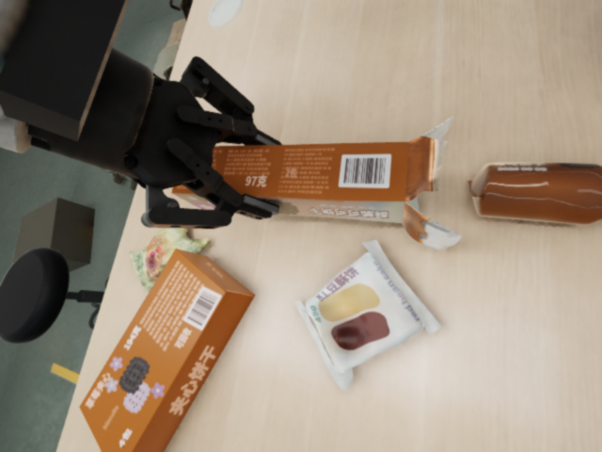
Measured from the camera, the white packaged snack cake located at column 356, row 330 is 24.6 centimeters away.
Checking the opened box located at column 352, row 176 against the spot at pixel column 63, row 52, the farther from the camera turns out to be the opened box located at column 352, row 176.
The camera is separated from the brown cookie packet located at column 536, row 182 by 21.0 centimeters.
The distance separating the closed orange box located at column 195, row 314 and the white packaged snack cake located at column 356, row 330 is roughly 16.4 centimeters.
